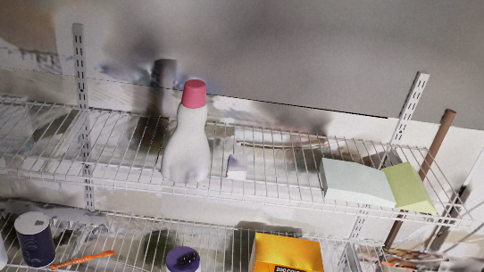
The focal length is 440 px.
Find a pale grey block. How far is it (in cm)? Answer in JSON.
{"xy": [365, 183], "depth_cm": 97.3}
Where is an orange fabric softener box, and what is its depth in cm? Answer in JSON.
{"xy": [280, 262], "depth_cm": 112.0}
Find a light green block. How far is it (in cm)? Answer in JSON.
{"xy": [397, 177], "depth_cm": 102.7}
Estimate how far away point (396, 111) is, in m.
1.164
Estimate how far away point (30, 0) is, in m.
1.029
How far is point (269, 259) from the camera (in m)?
1.122
